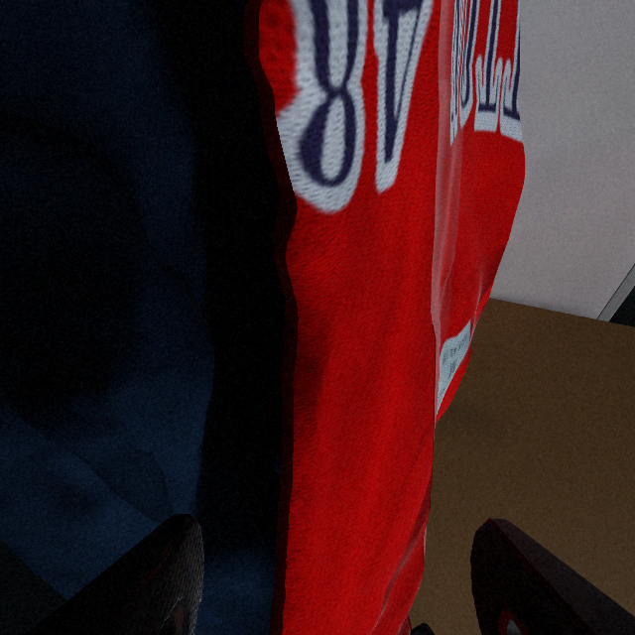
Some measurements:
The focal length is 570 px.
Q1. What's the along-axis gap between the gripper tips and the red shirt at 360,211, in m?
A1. approx. 0.036 metres

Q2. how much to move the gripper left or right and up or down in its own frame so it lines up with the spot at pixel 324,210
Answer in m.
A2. left: 0.003 metres, up: 0.049 metres

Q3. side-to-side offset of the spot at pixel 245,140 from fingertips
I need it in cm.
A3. left: 2.4 centimetres

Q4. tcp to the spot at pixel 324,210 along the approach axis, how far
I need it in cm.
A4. approx. 3.0 centimetres

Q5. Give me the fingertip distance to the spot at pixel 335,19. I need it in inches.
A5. approx. 3.3 inches

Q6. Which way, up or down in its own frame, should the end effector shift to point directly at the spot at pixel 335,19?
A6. up

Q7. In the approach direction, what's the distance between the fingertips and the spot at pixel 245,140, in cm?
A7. approx. 8.1 centimetres

